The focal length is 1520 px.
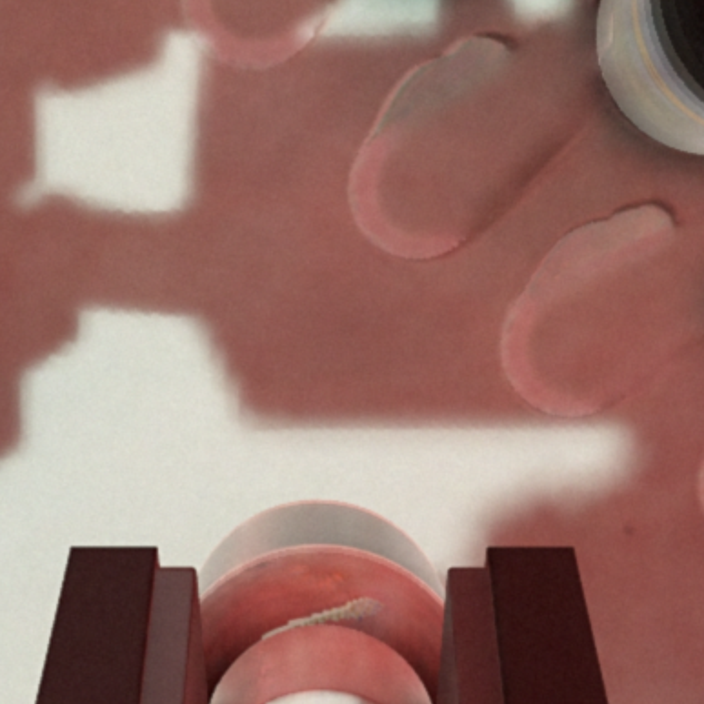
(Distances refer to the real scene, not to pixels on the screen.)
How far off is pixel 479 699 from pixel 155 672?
0.02 metres

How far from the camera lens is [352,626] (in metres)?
0.13

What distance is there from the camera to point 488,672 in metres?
0.11

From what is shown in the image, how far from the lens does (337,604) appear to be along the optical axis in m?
0.13

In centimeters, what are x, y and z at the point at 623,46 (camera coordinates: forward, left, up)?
(29.5, -5.2, 5.8)

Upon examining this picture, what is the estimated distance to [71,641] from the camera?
10.7cm

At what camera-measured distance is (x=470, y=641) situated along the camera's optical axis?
10.8 cm

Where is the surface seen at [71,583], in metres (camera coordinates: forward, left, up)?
(0.111, 0.021, -0.017)

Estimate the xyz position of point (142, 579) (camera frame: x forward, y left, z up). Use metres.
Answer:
(0.112, 0.015, -0.017)

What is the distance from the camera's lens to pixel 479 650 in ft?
0.35

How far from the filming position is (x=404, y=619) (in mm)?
133

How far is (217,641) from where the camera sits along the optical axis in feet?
0.43

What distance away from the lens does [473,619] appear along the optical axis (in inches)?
4.33
